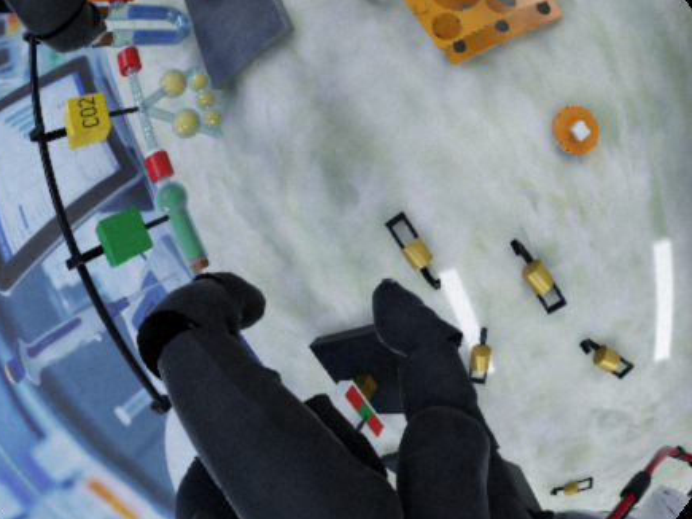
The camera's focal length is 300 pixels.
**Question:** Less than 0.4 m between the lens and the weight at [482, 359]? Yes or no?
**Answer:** Yes

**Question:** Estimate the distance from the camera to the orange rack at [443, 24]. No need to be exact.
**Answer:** 0.16 m

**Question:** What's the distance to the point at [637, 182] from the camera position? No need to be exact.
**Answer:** 0.14 m

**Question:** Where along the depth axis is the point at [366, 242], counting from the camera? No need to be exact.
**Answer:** 0.28 m

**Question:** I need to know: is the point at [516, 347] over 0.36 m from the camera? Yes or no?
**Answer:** No

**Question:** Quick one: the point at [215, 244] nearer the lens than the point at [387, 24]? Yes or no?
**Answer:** No

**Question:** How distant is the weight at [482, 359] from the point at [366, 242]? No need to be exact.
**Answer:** 0.16 m

